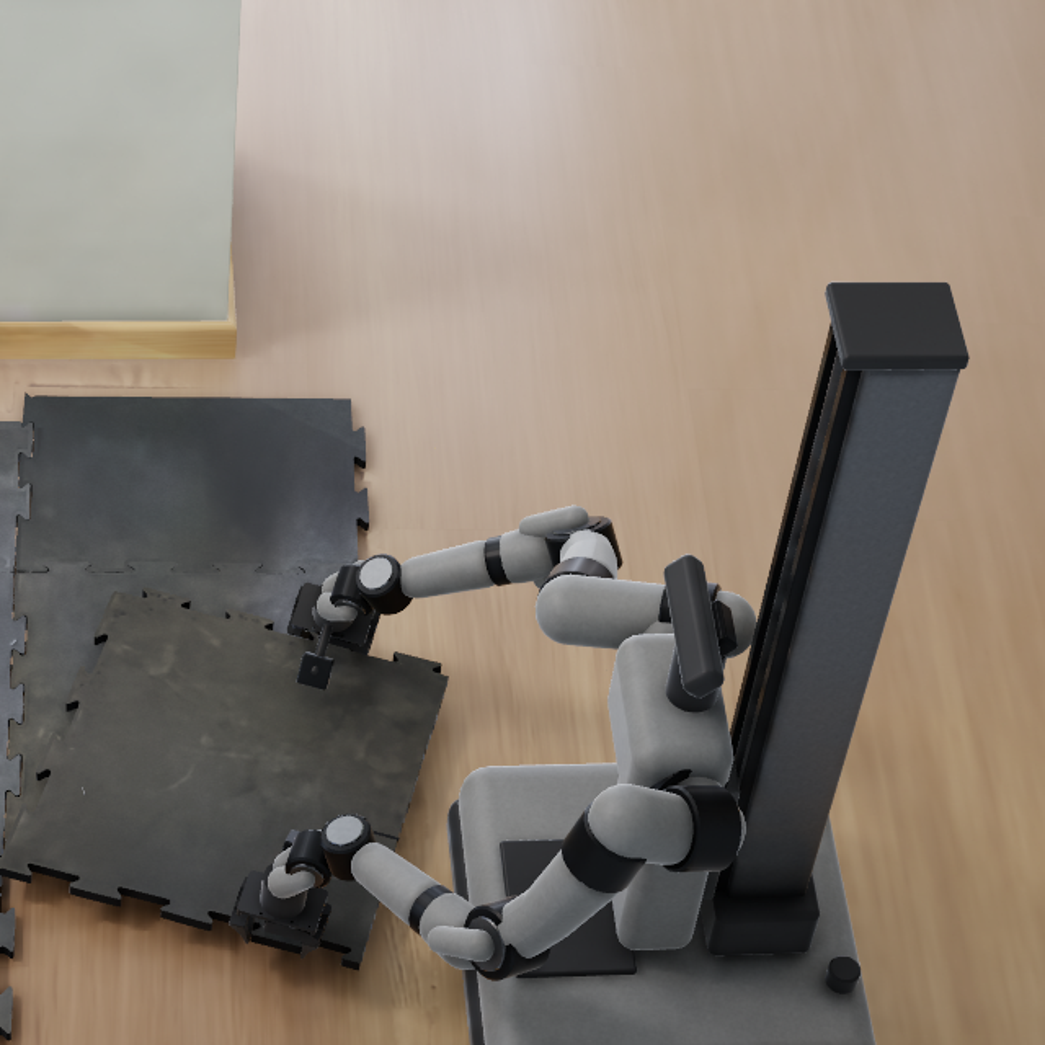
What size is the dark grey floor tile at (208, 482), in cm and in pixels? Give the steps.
Physical span ~ 47.8 cm
Opposite edges: (19, 482), (354, 482)
Span in the image = 354 - 19 = 335 px
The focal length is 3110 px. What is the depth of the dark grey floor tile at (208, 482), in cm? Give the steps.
Depth = focal length * physical span / span in the image = 3110 * 47.8 / 335 = 443.8 cm
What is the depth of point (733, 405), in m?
4.706
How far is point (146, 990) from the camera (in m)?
3.925
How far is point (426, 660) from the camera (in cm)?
425.4
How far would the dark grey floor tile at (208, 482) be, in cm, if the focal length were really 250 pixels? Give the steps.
Depth = focal length * physical span / span in the image = 250 * 47.8 / 335 = 35.7 cm
